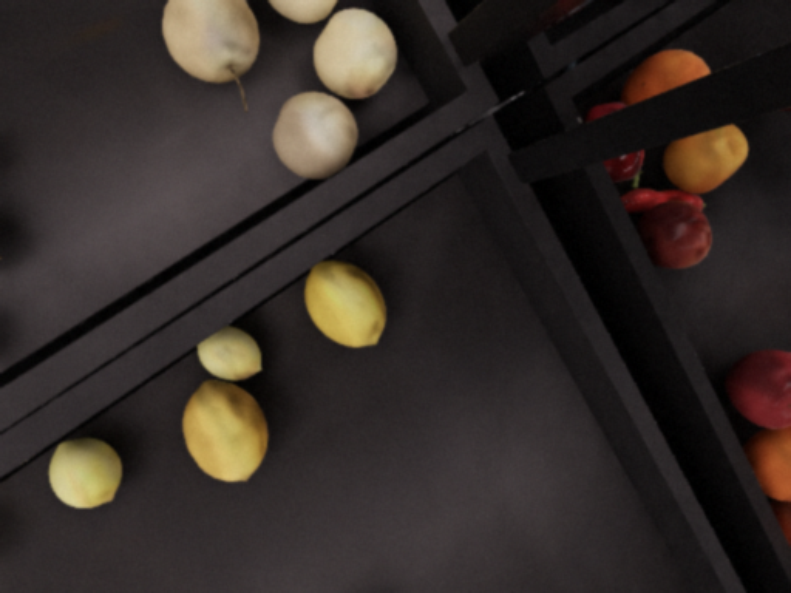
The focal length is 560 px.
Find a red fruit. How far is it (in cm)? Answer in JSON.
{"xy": [665, 227], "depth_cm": 63.0}
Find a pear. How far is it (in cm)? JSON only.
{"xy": [353, 36], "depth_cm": 46.4}
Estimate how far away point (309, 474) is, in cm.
53.5
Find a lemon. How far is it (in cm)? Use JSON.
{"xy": [90, 460], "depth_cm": 42.6}
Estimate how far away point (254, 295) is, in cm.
44.5
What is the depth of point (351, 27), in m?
0.47
